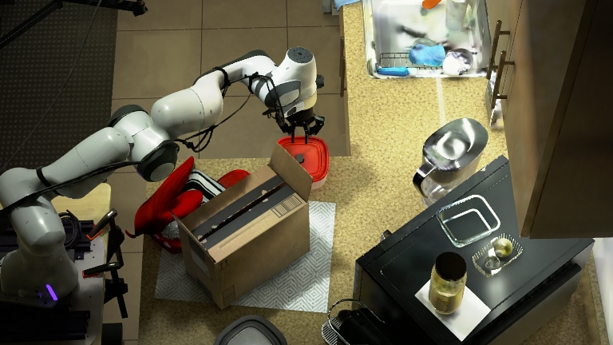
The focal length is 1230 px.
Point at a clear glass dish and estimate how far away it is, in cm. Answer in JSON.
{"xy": [481, 223], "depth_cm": 317.8}
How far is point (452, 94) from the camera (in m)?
3.797
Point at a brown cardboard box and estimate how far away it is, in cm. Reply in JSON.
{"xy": [271, 210], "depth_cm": 326.9}
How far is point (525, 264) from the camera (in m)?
3.116
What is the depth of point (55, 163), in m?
3.030
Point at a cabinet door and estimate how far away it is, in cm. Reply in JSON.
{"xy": [537, 76], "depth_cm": 258.0}
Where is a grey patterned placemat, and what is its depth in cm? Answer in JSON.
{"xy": [298, 283], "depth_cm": 342.1}
